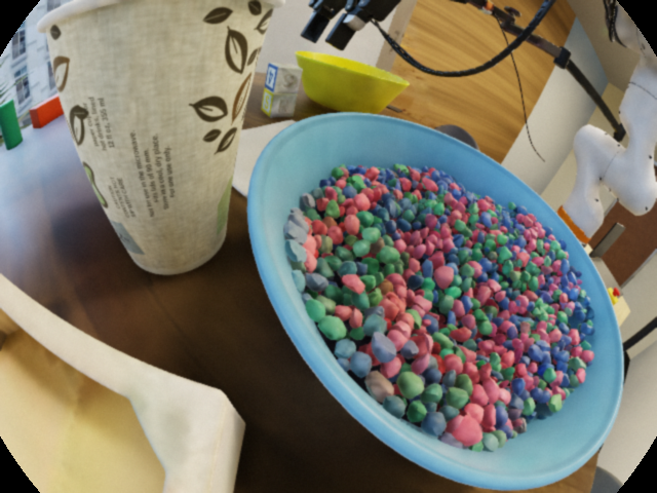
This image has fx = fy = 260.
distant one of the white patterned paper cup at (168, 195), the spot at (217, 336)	spot at (217, 336)
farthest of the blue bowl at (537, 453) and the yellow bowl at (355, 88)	yellow bowl
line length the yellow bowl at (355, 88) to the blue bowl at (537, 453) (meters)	0.35
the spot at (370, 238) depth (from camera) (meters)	0.09
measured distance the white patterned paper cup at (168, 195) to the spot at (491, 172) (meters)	0.18
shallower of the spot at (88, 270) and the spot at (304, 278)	spot at (304, 278)
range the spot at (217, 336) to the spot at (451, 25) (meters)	2.23
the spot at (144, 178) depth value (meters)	0.07
